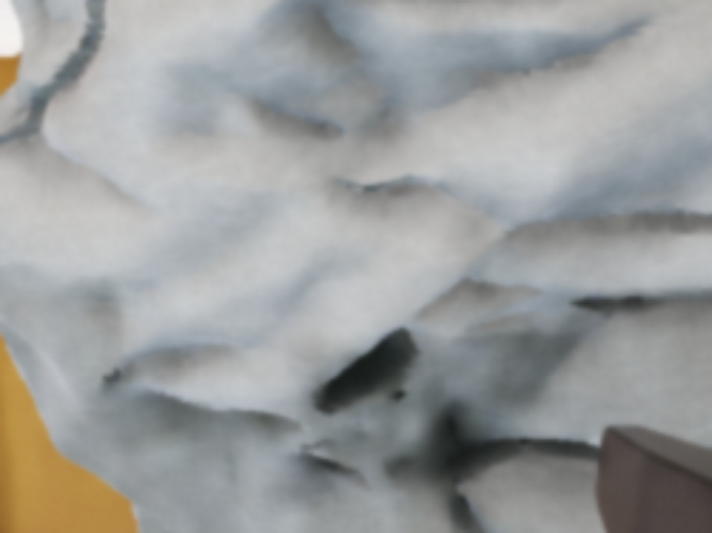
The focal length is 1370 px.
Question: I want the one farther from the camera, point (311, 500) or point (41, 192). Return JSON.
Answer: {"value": "point (311, 500)"}

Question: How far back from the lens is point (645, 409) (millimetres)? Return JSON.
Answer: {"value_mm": 261}

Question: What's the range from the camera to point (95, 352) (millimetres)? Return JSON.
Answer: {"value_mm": 261}

